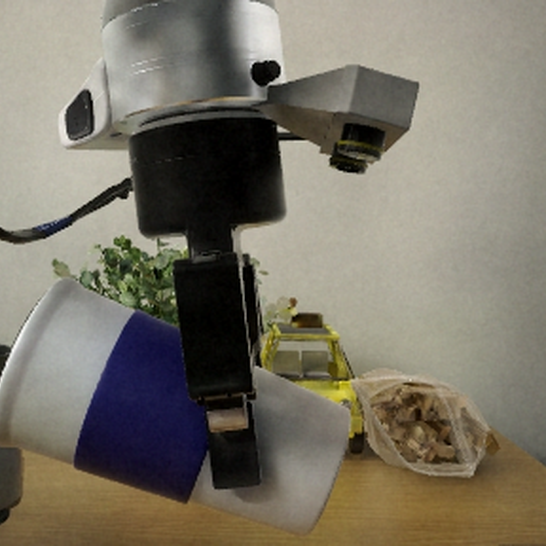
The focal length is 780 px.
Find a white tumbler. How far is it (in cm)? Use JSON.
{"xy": [109, 374], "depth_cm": 35.2}
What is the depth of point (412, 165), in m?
1.030
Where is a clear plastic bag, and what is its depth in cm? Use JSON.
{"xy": [402, 433], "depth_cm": 76.4}
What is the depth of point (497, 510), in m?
0.655
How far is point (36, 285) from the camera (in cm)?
101.5
